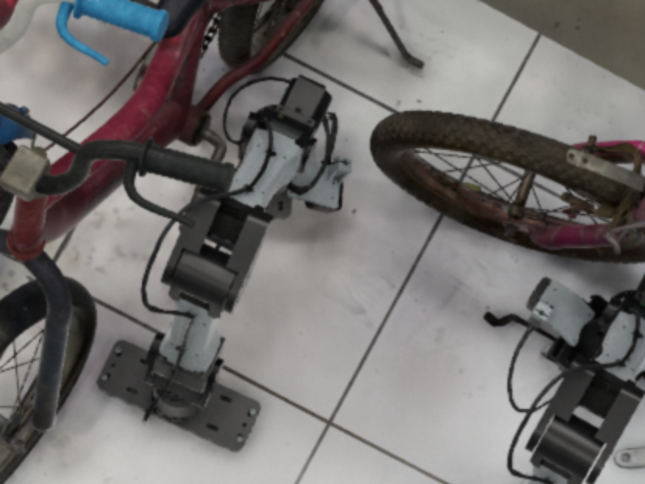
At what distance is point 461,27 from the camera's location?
5202 millimetres

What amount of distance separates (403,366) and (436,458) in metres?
0.125

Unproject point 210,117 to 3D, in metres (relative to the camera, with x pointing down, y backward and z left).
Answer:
(-0.151, -4.923, 0.137)

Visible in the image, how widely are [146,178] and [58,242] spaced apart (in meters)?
0.139

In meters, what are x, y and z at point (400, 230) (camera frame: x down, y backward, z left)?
(-0.015, -5.120, -0.099)

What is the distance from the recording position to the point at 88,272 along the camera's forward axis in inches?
199.99

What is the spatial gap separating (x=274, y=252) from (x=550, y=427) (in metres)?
0.611

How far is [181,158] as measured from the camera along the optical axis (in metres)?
4.315

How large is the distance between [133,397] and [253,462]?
0.560ft

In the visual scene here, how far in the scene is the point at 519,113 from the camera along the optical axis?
5174 millimetres

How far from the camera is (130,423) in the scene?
16.495 feet

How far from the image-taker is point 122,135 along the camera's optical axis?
15.047 feet

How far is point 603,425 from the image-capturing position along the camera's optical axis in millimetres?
4618

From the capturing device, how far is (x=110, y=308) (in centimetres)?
506.8

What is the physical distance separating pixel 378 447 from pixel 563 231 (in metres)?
0.390

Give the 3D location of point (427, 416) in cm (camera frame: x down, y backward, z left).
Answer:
(21.8, -505.3, -13.1)

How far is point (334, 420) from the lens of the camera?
5.044 meters
